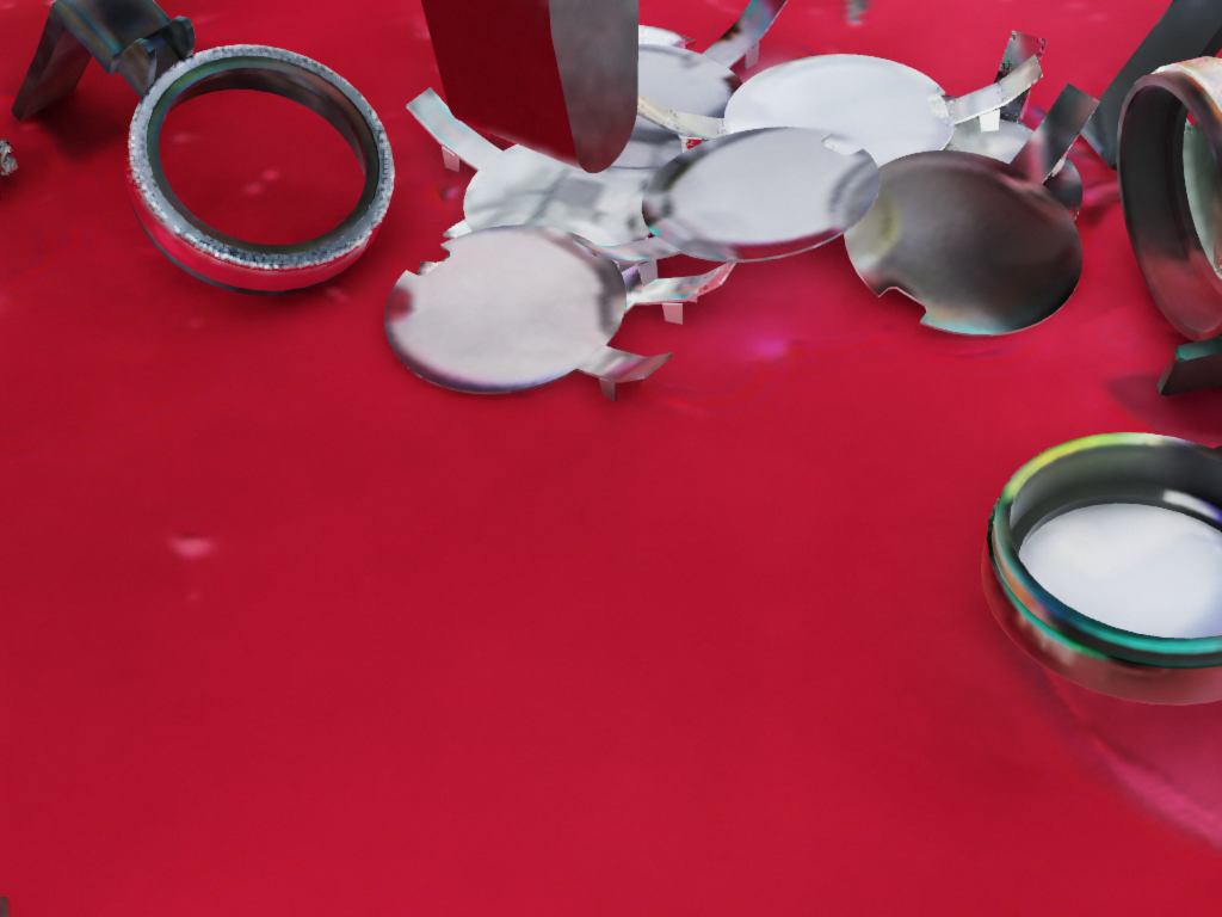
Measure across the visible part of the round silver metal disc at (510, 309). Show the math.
Actual span ~ 6.1 cm
Edge pixels: (386, 302), (623, 316)
Span in pixels = sqrt((623 - 386)**2 + (316 - 302)**2) = 237 px
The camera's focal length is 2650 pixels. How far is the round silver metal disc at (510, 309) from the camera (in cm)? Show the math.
Distance from the camera = focal length * actual span / span in pixels = 2650 * 6.1 / 237 = 68.2 cm
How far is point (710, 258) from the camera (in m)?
0.653
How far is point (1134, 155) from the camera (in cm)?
65.5
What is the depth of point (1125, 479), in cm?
57.2
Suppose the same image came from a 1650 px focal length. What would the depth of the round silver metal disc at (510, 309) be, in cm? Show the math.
Distance from the camera = focal length * actual span / span in pixels = 1650 * 6.1 / 237 = 42.5 cm
